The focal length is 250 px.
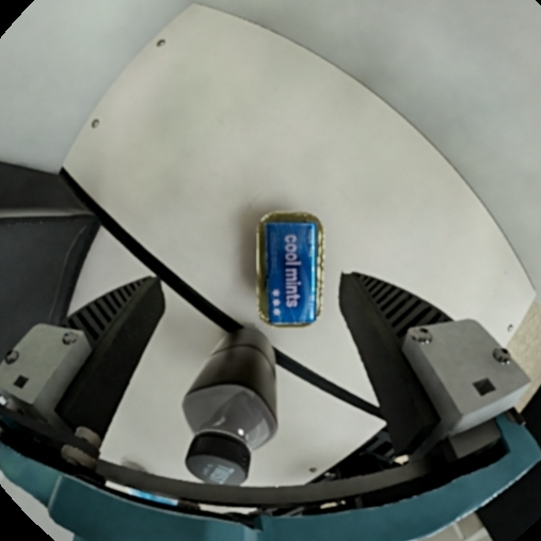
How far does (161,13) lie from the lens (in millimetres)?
179

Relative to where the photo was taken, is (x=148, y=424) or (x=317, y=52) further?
(x=148, y=424)

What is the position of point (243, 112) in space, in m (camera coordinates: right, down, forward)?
(-0.031, -0.169, 0.229)

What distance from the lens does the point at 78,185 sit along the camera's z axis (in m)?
0.251

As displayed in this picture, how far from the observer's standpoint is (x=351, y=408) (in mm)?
286

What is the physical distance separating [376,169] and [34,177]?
1.337 feet

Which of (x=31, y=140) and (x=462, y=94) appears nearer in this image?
(x=462, y=94)

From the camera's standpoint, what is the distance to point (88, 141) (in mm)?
240

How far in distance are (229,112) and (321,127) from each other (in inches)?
3.96

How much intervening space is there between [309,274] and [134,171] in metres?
0.230

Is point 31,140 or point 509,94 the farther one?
point 31,140

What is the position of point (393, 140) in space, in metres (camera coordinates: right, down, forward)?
(0.135, -0.144, 0.226)

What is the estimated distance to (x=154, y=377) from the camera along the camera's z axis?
0.954 ft

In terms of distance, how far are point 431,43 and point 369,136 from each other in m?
0.127

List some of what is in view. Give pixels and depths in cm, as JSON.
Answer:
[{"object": "bottle", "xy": [233, 372], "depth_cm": 16.7}]

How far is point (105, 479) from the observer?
0.039 metres

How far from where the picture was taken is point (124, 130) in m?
0.237

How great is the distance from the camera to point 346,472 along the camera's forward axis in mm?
288
